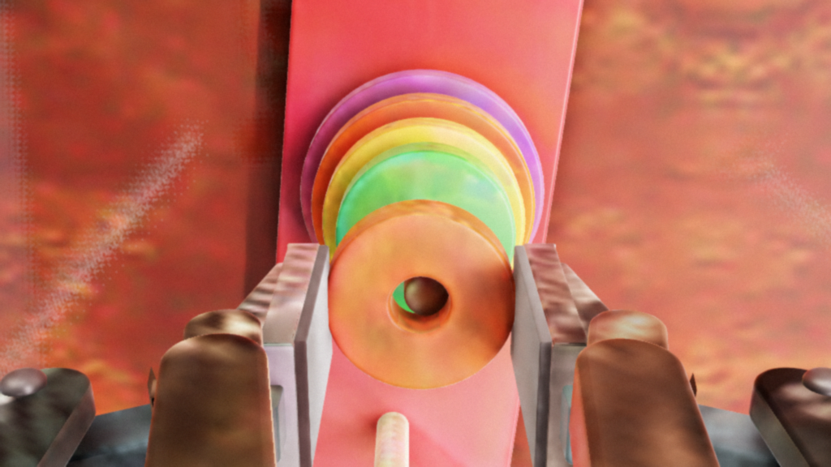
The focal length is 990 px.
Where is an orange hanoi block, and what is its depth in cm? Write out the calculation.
Position in the image: (445, 233)
Endpoints: (421, 199), (421, 388)
Span in the image = 388 - 199 = 189 px
Physical span ≈ 3.1 cm
Distance = focal length * physical span / span in the image = 990 * 3.1 / 189 = 16.2 cm
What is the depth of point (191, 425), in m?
0.076
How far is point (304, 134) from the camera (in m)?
0.212
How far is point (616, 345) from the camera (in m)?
0.089
